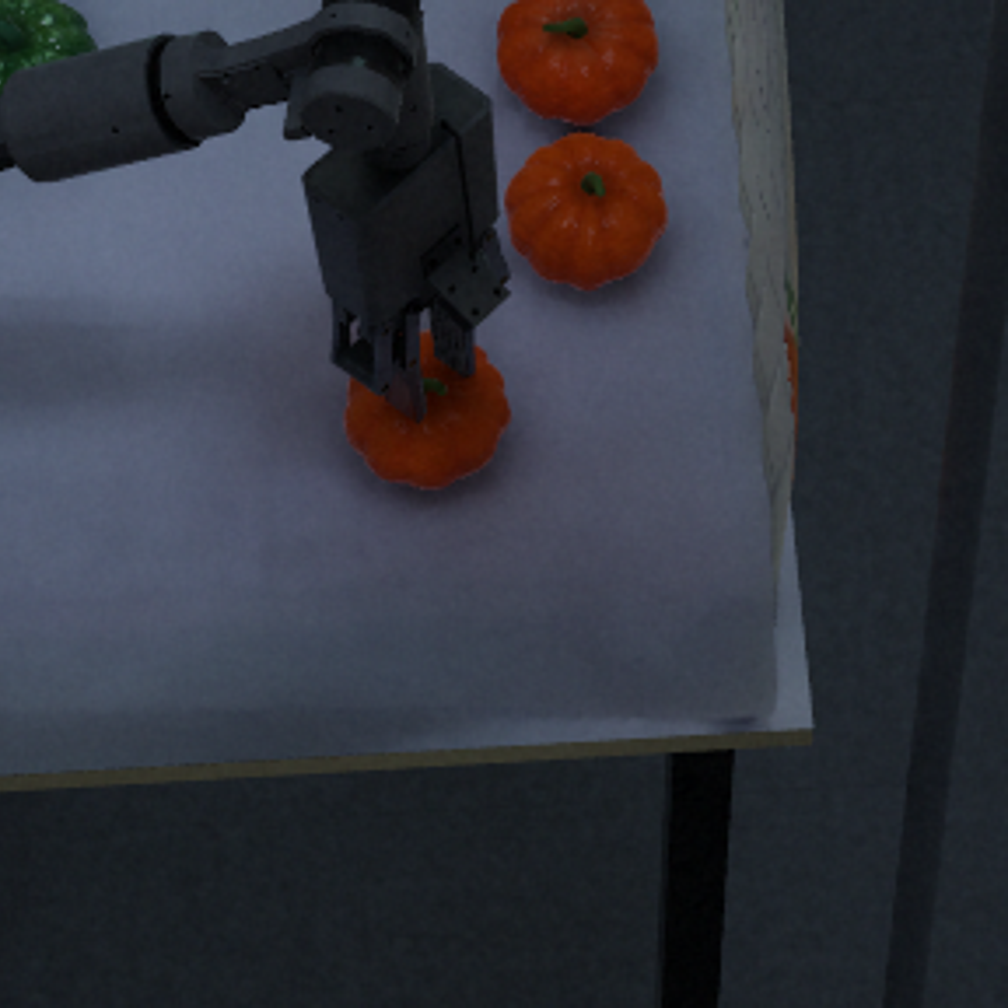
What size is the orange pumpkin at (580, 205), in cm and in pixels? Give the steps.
True size ~ 8.4 cm
Edges: (529, 154), (640, 265)
Size in pixels = sqrt((640 - 529)**2 + (265 - 154)**2) = 157 px
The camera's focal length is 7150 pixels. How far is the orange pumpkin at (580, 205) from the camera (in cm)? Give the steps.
Distance from the camera = focal length * true size / size in pixels = 7150 * 8.4 / 157 = 382.5 cm
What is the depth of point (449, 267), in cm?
354.3
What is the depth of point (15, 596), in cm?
368.4
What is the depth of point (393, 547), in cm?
368.7
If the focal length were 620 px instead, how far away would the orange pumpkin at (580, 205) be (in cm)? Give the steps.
Distance from the camera = focal length * true size / size in pixels = 620 * 8.4 / 157 = 33.2 cm
